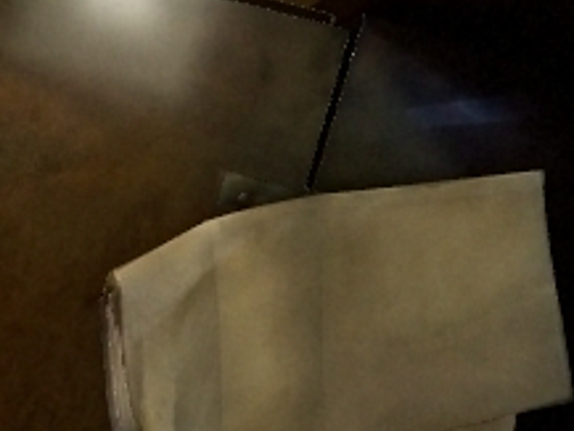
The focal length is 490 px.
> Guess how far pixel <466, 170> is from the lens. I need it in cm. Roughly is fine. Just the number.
20
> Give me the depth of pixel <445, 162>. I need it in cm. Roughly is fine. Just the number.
19
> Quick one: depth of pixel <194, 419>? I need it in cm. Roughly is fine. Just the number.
12
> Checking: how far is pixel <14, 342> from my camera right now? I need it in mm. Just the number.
155
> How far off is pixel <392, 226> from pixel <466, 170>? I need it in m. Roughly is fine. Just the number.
0.04
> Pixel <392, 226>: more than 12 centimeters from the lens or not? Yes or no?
yes
